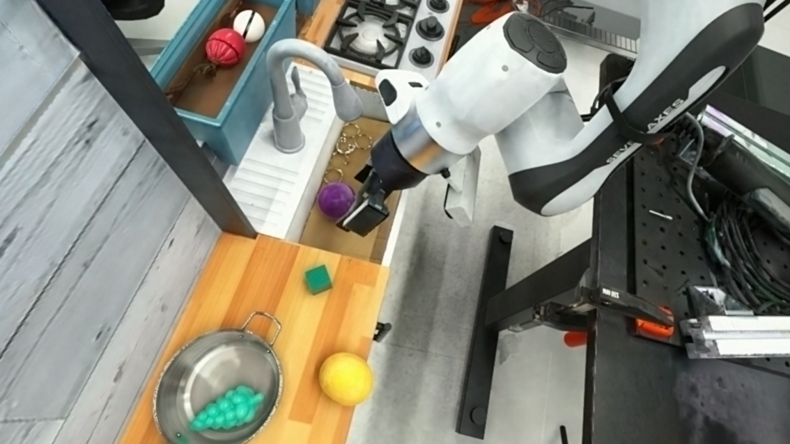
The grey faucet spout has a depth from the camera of 514 millimeters.
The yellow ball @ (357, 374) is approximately 64 millimeters in width.
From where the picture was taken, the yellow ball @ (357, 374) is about 464 millimeters away.
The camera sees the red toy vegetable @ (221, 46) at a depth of 494 millimeters.
